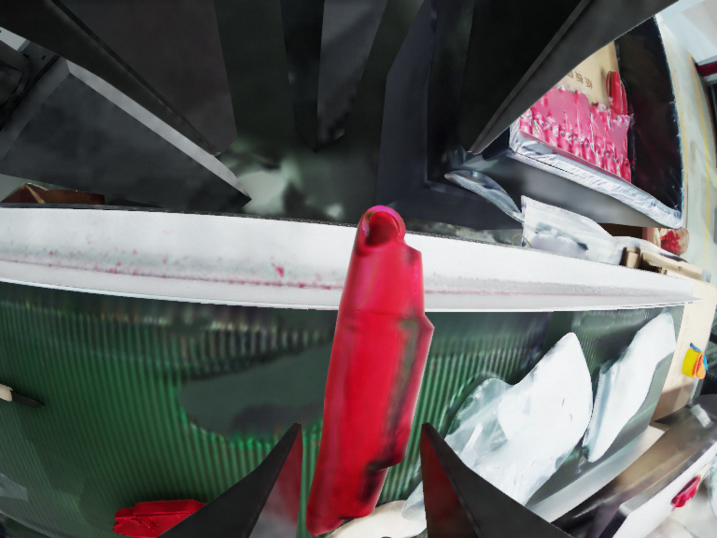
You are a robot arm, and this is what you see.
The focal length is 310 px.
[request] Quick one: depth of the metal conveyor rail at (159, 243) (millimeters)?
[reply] The depth is 152 millimetres.
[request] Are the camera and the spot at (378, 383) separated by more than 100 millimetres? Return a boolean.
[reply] False
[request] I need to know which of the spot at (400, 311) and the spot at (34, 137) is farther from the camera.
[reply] Probably the spot at (34, 137).
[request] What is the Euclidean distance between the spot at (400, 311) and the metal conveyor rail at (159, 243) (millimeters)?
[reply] My estimate is 141 millimetres.
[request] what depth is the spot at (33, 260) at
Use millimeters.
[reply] Around 124 millimetres.
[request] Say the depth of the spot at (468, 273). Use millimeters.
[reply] I'd say 208 millimetres.
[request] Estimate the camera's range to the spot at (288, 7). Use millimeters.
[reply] Somewhere near 430 millimetres.
